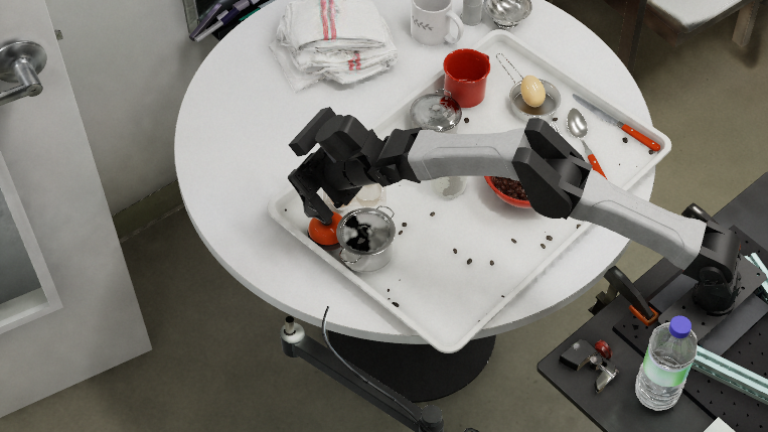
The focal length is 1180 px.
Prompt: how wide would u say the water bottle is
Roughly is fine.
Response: 7 centimeters

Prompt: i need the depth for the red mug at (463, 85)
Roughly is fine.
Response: 223 centimeters

